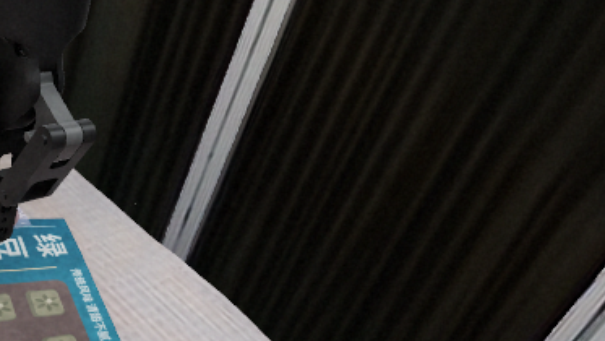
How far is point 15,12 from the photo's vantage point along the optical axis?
249mm

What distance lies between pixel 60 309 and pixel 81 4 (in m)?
0.187

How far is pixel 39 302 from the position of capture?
1.180ft

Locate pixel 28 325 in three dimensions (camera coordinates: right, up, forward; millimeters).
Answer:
(-156, -88, 342)

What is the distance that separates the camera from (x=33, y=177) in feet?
0.906

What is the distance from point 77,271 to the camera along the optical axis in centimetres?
39.4

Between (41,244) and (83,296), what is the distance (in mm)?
53

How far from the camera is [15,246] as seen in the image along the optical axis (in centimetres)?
39.1

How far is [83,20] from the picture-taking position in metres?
0.283

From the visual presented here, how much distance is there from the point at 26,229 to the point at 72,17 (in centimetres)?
19.5

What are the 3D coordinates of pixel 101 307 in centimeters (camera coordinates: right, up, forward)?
(-12.5, -8.5, 37.7)

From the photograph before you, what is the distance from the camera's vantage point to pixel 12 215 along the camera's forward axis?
0.318m

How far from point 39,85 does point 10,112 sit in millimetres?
23

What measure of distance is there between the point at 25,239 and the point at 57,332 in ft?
0.272

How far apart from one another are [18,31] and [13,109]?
0.039 m

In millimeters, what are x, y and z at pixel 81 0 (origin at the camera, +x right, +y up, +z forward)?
(-98, 75, 272)

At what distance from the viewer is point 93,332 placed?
14.09 inches

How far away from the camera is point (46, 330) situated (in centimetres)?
34.5
